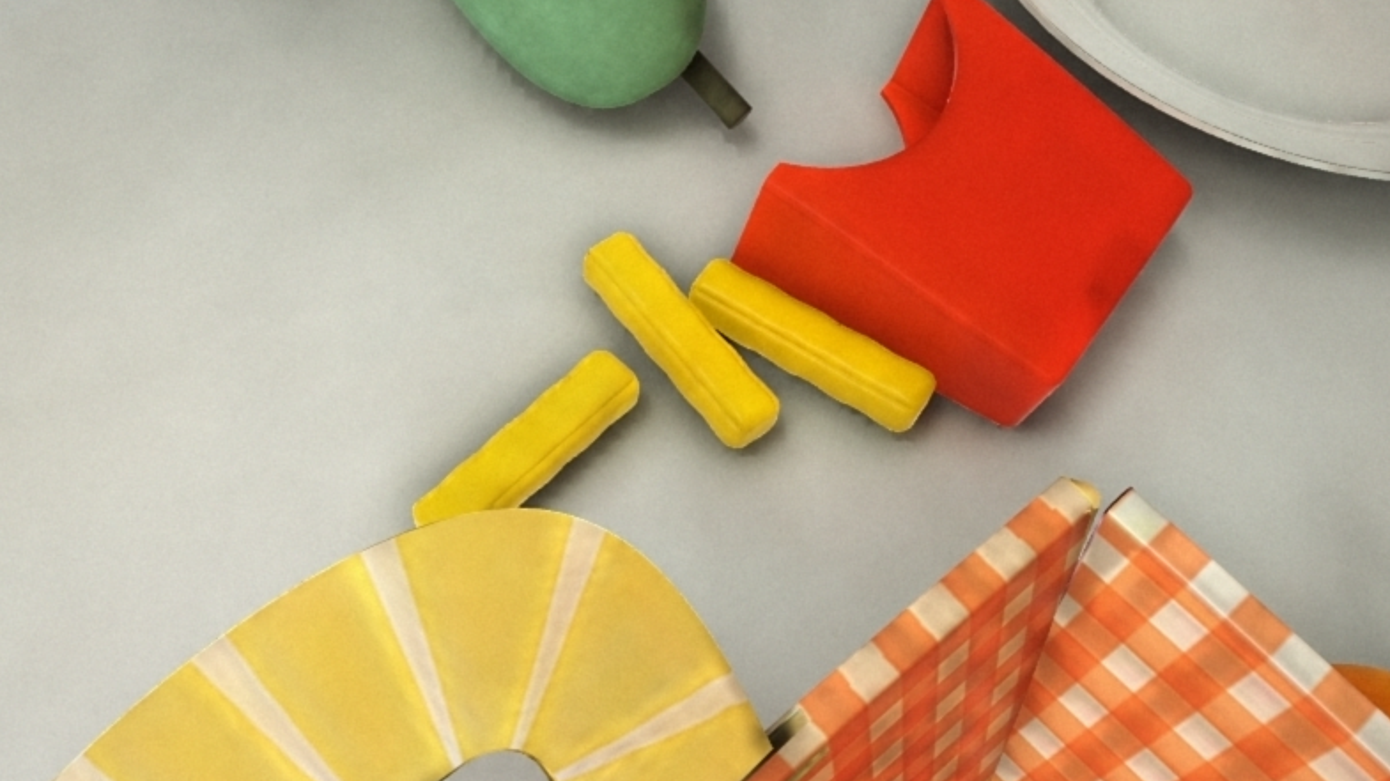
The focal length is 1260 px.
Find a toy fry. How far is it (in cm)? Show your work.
Pixel: (895, 383)
Edges: (696, 279), (924, 408)
Apparent span = sqrt((924 - 696)^2 + (408 - 279)^2) = 262 px
Actual span: about 5.3 cm
Depth = focal length * actual span / apparent span = 1260 * 5.3 / 262 = 25.5 cm
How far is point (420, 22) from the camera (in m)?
0.306
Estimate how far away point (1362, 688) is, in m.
0.193
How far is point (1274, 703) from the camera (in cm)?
13.5
